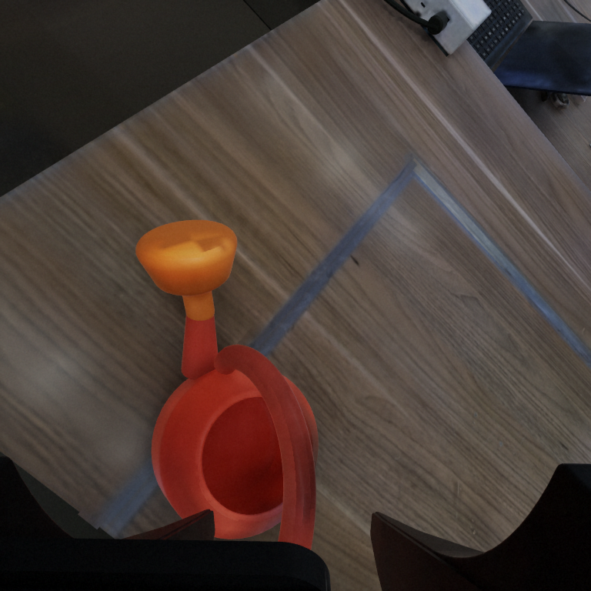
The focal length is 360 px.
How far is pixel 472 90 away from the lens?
0.53 meters

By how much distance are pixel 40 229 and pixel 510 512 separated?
1.674ft

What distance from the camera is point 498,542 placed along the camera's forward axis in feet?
1.20

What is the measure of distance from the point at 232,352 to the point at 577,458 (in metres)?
0.47

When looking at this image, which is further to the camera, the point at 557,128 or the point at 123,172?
the point at 557,128

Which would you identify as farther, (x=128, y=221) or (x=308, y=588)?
(x=128, y=221)

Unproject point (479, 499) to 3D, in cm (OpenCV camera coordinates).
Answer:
(18.7, 20.8, 36.9)

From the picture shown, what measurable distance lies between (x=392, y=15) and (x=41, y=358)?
57.3cm

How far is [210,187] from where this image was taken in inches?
12.93

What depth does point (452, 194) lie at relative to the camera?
0.46m

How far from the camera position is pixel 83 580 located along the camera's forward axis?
0.03 metres

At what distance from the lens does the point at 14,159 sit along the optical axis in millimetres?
1048

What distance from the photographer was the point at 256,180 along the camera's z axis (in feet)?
1.15

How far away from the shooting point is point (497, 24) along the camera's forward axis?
2.284 ft

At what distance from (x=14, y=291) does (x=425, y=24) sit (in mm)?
563

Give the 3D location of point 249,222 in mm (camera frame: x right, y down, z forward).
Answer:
(-42, -67, 336)
